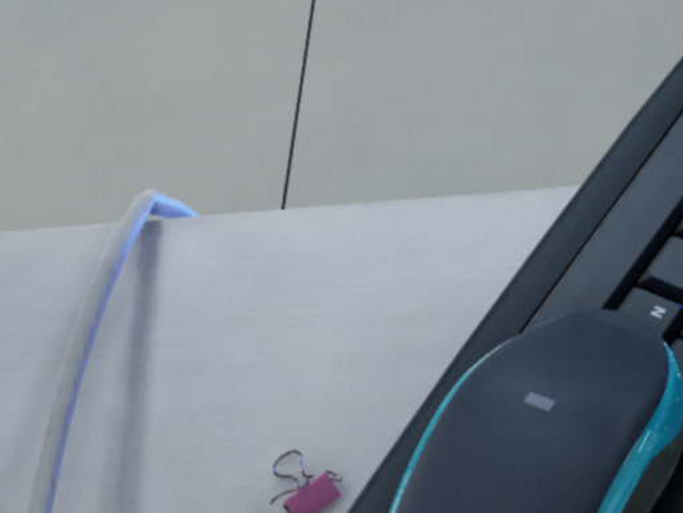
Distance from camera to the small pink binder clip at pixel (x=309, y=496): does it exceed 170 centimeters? no
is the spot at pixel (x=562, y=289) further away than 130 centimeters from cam no
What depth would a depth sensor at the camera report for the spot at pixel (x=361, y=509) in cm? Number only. 78
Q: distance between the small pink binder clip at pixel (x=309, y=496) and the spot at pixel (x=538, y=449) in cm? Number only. 16
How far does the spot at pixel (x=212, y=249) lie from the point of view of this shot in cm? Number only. 94
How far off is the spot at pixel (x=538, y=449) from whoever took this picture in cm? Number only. 72
